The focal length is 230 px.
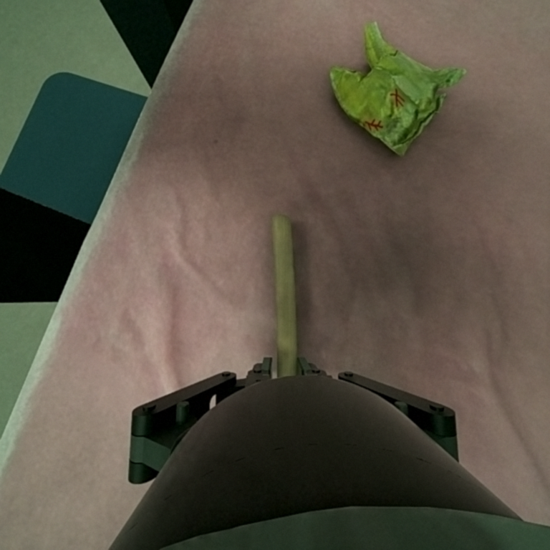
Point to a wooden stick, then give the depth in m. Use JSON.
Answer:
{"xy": [286, 329], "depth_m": 0.176}

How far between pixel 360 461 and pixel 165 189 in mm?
243

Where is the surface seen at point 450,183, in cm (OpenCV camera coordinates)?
(16.7, -8.7, 22.1)

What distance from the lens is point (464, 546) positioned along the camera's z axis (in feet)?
0.039

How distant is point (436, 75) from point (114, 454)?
42.1 centimetres

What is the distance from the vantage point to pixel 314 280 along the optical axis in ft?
0.690

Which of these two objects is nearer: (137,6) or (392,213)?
(392,213)

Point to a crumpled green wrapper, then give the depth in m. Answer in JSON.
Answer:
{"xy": [394, 89], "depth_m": 0.196}

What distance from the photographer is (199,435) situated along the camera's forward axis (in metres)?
0.044

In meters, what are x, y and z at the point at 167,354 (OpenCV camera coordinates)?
(-0.093, 0.069, 0.201)

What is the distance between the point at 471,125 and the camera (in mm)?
227

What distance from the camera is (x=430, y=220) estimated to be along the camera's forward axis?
21.7cm

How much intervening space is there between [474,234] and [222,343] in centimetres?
25.1

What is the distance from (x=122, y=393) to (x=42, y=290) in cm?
28.5

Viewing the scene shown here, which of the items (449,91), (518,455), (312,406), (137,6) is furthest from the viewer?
(137,6)

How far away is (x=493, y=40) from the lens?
0.236 metres

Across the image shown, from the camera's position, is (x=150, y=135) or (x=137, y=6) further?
(x=137, y=6)

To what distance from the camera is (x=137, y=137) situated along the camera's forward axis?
0.729 feet

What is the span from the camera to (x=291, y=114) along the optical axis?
0.742ft
